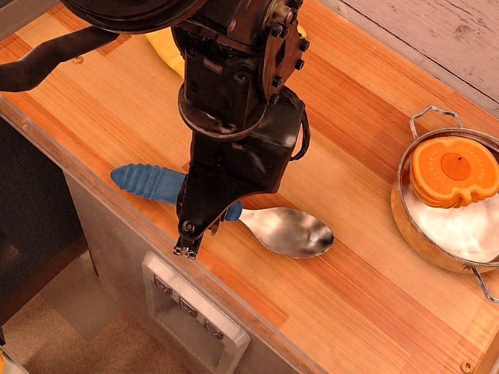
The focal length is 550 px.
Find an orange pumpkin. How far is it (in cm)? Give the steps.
Pixel: (448, 170)
Edges: (454, 136), (457, 208)
Apparent size = sqrt((457 - 454)^2 + (208 - 136)^2) = 72 px
Real size: about 4.8 cm
Depth = focal length * real size / apparent size = 550 * 4.8 / 72 = 36.7 cm
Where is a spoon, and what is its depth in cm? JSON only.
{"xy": [284, 225], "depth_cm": 33.8}
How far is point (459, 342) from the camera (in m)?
0.334
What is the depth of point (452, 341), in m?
0.334
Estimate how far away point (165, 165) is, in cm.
37.5
